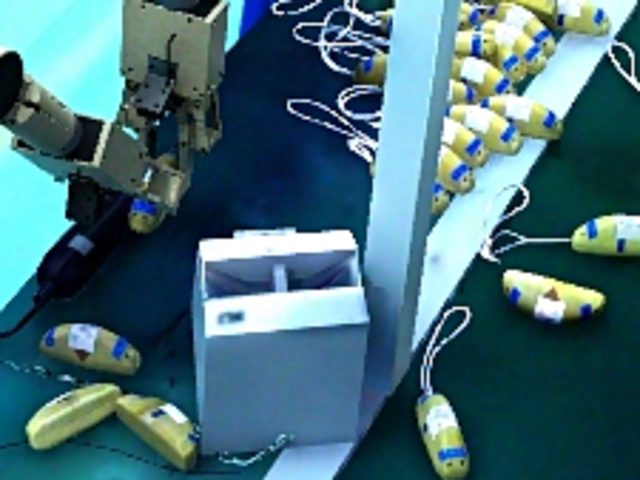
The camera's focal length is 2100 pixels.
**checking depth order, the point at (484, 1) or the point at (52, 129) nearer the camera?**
The point at (52, 129).

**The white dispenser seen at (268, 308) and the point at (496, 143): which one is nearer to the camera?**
The white dispenser seen at (268, 308).

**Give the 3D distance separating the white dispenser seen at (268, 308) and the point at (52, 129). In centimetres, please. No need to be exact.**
24 centimeters.

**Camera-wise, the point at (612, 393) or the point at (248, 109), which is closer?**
The point at (612, 393).

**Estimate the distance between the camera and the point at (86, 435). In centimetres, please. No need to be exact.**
178 centimeters.

